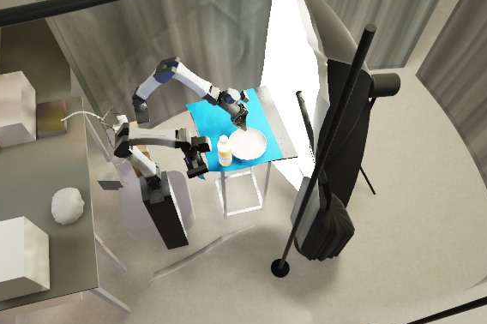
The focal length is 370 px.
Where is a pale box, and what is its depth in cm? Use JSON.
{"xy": [13, 263], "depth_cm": 150.0}
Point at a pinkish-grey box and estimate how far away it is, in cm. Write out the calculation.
Position in the image: (9, 90)
Edge pixels: (9, 73), (9, 145)
Apparent size = 145 - 73 = 72 px
Physical size ≈ 40.6 cm
Distance from the camera = focal length × physical size / apparent size = 370 × 40.6 / 72 = 208.6 cm
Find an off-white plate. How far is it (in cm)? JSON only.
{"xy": [240, 144], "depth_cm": 192.8}
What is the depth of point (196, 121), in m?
2.00
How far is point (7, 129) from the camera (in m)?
1.93
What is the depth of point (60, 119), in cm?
205.9
